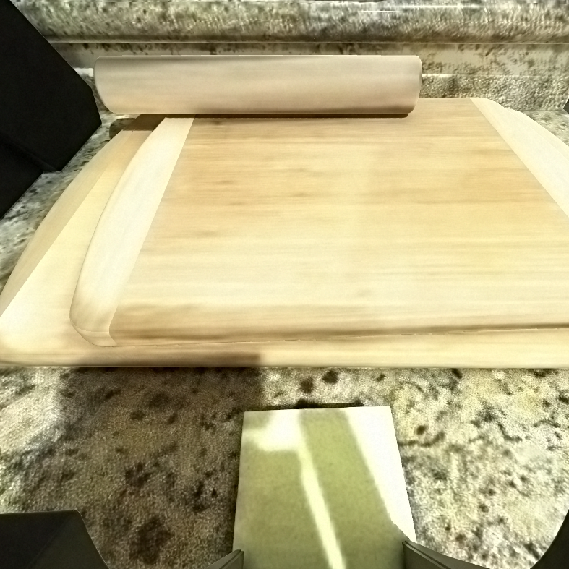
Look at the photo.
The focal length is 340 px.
**Depth of point <228, 536> from the viewer?
1. 3.3 inches
2. 5.8 inches**
2. 5.8 inches

**Estimate the distance that separates the cutting board at pixel <336, 188> and the rolling pin at pixel <387, 77>.
1. 3.3 inches
2. 2.2 inches
3. 1.4 inches
4. 5.0 inches**
4. 5.0 inches

**I'd like the distance from the camera to the cutting board at pixel <336, 188>.
1. 20.9 inches
2. 44.9 inches
3. 9.7 inches**
3. 9.7 inches

**What's the distance to the rolling pin at pixel <387, 77> from the camera position?
1. 11.2 inches
2. 5.7 inches**
1. 11.2 inches

**How far into the scene is point <76, 30>, counting from the camera?
1. 28.8 inches
2. 13.5 inches
3. 19.7 inches**
2. 13.5 inches

**What distance separates point <467, 384> from the camera?
1. 3.3 inches
2. 15.5 inches
3. 1.5 inches
4. 7.1 inches**
4. 7.1 inches

**Is point <9, 237> more remote from the camera than point <50, 346>?
1. Yes
2. No**
1. Yes

**Which is the far one, point <162, 212> or point <264, 299>?
1. point <162, 212>
2. point <264, 299>**
1. point <162, 212>

